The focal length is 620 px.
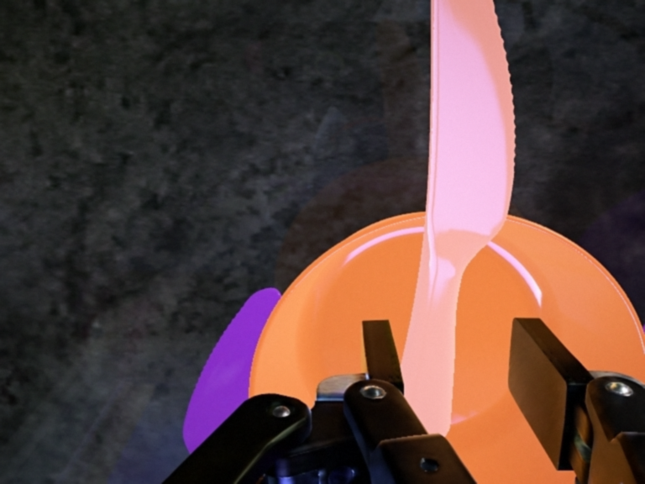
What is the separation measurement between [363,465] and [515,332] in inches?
2.54

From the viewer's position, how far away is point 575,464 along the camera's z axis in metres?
0.129

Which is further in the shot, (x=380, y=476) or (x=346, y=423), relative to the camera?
(x=346, y=423)

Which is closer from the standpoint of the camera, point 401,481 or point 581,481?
point 401,481

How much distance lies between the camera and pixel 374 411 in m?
0.115

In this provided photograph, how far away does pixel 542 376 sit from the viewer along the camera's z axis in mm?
144

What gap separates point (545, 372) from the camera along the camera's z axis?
0.142 meters

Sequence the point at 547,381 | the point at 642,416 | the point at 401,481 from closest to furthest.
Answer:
the point at 401,481, the point at 642,416, the point at 547,381

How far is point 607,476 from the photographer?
0.105m

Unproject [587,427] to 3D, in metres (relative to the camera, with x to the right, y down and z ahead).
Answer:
(0.052, 0.037, 0.123)

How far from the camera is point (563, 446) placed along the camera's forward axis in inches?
5.25

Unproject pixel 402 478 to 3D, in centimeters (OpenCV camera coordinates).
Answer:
(1.2, 3.4, 9.0)

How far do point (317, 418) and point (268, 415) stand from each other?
1.3 cm

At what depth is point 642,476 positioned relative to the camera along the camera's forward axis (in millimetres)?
90

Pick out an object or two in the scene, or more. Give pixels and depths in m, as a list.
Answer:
- pink utensil (470,213): 0.166 m

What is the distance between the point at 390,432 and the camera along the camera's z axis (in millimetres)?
108

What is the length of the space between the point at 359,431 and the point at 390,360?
33 mm

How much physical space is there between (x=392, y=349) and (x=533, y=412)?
3.8 cm
